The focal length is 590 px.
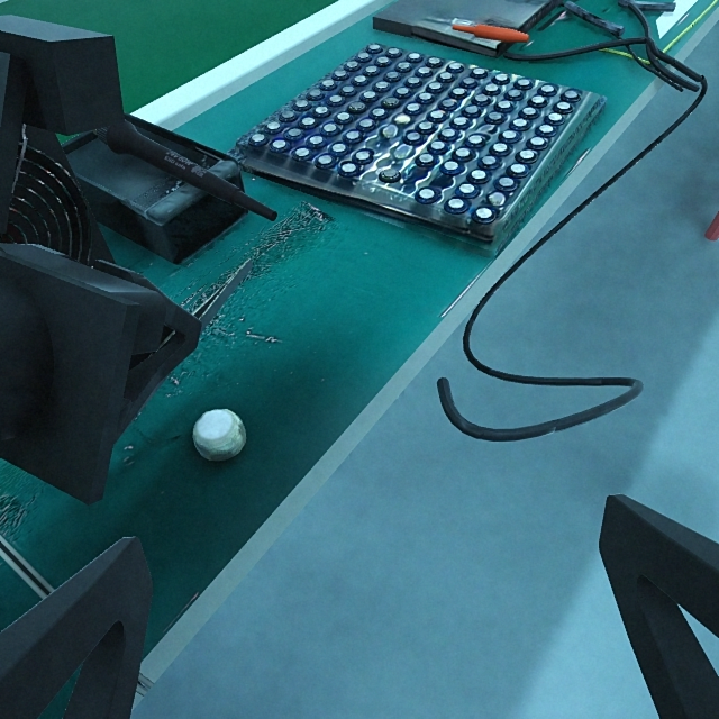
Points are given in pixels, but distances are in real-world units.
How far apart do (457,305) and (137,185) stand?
0.730ft

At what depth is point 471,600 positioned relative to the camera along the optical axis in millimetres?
959

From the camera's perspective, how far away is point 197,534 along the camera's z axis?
267mm

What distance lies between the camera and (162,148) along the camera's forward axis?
0.377m

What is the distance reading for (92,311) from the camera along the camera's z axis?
0.176 m

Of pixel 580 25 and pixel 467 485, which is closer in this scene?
pixel 580 25

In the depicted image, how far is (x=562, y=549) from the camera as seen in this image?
1006 millimetres

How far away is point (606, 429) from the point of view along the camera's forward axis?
3.787 ft

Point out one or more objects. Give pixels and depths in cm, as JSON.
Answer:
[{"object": "clear plastic tray", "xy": [398, 210], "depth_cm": 40.1}, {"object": "black cord", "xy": [446, 389], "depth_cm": 24.5}, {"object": "white short cylinder", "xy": [212, 439], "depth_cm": 28.4}]

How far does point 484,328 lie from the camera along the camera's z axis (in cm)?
133.6

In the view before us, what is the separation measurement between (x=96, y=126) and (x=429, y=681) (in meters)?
0.917

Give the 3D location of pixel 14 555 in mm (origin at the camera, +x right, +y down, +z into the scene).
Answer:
(-154, 87, 265)

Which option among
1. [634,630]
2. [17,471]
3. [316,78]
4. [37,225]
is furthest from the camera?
[316,78]

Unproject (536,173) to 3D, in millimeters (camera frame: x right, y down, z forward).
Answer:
(123, -129, 412)

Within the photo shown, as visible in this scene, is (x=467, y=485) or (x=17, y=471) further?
(x=467, y=485)

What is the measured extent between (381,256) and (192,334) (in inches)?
5.96

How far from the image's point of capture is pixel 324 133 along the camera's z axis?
455 millimetres

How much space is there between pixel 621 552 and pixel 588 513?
1.031 m
